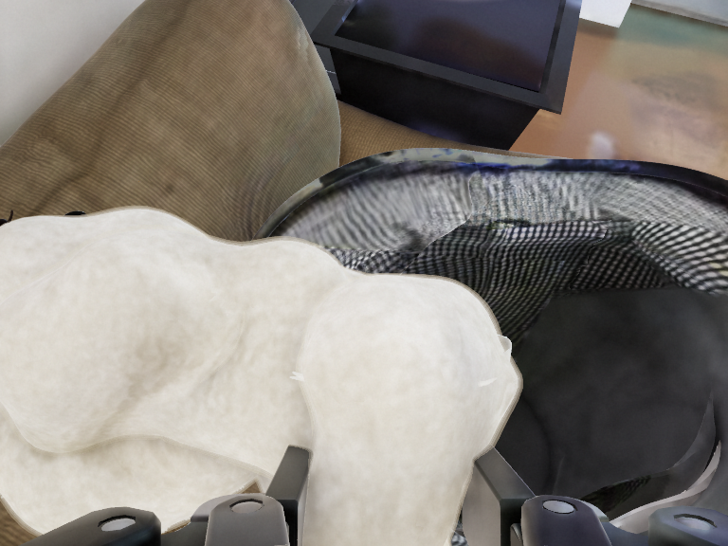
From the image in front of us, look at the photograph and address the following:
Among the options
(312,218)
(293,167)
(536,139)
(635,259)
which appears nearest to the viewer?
(312,218)

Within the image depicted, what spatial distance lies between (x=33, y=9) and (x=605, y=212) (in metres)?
0.655

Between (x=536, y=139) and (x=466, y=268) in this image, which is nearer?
(x=466, y=268)

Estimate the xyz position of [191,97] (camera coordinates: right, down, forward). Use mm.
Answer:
(-168, -172, 512)

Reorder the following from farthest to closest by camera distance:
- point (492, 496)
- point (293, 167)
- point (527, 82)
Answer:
1. point (527, 82)
2. point (293, 167)
3. point (492, 496)

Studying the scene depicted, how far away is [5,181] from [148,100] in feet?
0.463

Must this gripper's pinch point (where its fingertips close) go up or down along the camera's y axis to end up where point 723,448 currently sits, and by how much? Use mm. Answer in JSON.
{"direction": "down", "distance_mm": 72}

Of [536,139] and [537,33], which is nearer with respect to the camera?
[537,33]

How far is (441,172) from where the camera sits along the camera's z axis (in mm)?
416

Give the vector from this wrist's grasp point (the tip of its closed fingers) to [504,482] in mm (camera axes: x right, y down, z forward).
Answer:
(21, -12, -29)

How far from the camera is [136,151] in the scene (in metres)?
0.473

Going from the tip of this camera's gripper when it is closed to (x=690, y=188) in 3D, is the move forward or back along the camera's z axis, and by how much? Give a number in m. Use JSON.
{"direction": "forward", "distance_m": 0.271}

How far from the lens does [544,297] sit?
1.824 feet

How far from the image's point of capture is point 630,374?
0.539m

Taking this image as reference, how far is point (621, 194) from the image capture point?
0.426 meters

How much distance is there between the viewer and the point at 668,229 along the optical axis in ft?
1.413

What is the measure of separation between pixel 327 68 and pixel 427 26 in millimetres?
305

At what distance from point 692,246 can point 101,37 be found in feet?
2.456

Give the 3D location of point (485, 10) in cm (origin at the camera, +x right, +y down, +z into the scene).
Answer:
(18.4, -39.5, 78.9)

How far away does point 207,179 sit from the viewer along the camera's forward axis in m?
0.502

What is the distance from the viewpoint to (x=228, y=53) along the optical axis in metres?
0.550

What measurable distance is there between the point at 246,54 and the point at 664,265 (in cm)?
46.4

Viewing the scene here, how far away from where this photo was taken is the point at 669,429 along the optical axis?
18.26 inches

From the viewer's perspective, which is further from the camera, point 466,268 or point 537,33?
point 537,33

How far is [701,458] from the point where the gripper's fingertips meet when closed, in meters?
0.339

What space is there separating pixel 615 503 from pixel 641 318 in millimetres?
235

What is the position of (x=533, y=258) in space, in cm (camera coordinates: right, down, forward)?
(16.2, -1.4, 50.2)
